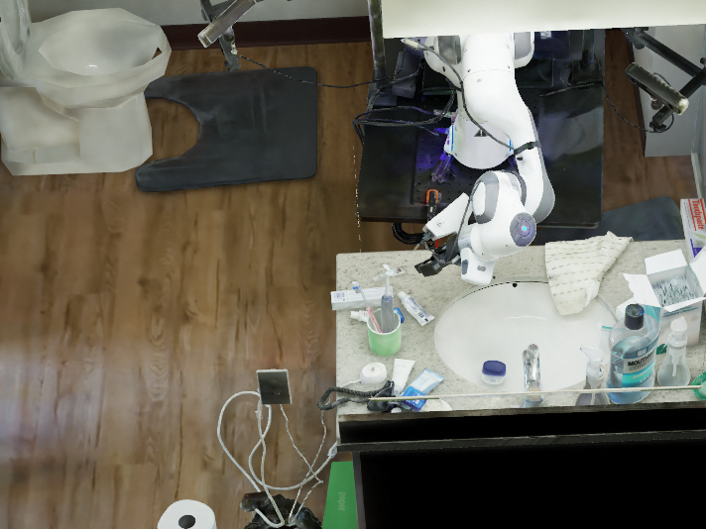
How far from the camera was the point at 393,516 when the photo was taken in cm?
453.2

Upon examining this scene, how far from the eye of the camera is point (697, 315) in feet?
14.369

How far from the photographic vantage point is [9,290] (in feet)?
19.106

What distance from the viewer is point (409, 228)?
5.907m

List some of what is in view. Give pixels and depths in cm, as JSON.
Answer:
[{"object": "patterned cloth", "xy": [566, 275], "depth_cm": 459.6}, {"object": "electric toothbrush", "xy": [387, 306], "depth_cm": 438.9}, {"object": "black coiled cord", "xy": [366, 394], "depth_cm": 439.3}, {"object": "toilet mat", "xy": [244, 123], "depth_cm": 623.2}]

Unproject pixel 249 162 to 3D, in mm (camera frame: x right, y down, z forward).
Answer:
(-322, -315, 6112)

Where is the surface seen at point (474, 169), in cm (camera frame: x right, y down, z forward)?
(30.2, -23.6, 490.5)

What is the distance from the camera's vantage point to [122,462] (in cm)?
537.9

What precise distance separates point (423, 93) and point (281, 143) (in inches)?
45.57

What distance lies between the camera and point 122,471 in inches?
211.00

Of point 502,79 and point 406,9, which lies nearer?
point 406,9

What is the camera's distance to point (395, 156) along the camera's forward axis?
497.2cm

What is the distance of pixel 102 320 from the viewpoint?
572.6cm

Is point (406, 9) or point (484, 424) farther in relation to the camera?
point (484, 424)

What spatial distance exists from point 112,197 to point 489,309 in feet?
5.846

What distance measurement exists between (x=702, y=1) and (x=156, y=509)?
2457 millimetres

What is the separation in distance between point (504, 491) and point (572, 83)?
3.914 ft

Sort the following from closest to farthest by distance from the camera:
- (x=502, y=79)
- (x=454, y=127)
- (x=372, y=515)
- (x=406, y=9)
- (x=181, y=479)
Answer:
(x=406, y=9), (x=502, y=79), (x=372, y=515), (x=454, y=127), (x=181, y=479)
